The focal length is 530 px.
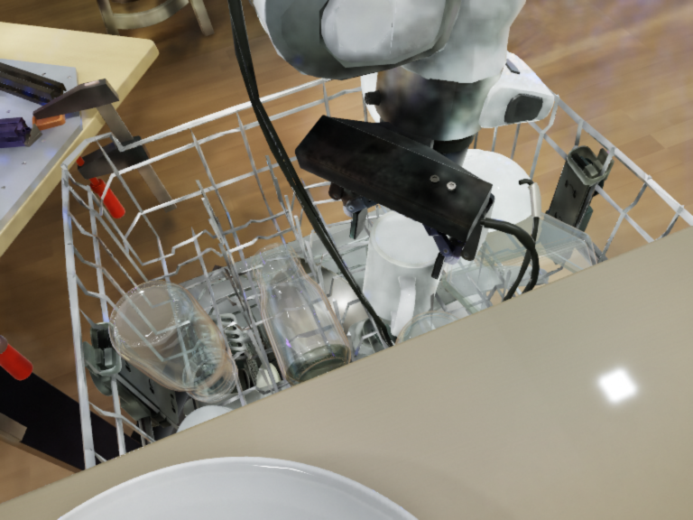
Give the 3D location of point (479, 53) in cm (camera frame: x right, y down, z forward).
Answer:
(8.5, -13.1, 33.6)

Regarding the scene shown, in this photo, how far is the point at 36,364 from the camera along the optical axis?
1.293 meters

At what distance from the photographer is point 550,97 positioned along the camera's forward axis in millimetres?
390

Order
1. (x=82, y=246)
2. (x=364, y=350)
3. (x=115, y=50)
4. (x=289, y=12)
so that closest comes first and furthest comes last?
1. (x=289, y=12)
2. (x=364, y=350)
3. (x=115, y=50)
4. (x=82, y=246)

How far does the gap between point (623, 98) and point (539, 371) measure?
1.684m

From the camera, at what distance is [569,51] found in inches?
70.01

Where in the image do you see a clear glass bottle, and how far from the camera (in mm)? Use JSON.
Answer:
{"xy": [178, 339], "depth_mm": 433}

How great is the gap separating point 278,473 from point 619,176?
1526 mm

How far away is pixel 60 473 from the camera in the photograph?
1.138 m

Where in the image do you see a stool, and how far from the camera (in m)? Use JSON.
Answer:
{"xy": [110, 25], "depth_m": 1.840}

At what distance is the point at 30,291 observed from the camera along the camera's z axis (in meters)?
1.419

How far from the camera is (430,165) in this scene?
352 mm

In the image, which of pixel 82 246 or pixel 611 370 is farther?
pixel 82 246

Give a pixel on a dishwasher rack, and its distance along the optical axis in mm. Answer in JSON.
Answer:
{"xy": [111, 378], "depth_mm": 451}

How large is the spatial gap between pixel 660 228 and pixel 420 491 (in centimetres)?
138.9

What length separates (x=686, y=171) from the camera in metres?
1.444

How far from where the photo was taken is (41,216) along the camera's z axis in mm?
1571

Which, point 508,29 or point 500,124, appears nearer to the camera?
point 508,29

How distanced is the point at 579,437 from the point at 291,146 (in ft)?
4.960

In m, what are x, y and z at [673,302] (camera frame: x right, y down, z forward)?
(0.151, 0.020, 0.243)
